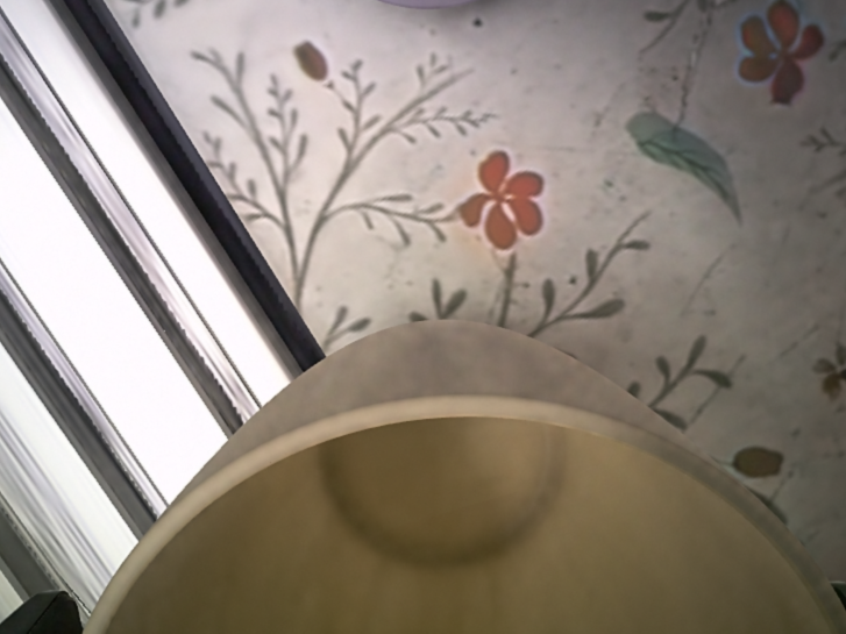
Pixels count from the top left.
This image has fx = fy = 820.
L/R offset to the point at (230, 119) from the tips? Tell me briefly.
Should be 1.6in to the left.
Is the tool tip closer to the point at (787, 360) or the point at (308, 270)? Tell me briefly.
the point at (308, 270)
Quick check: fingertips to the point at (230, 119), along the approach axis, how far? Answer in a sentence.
It's 3.9in.
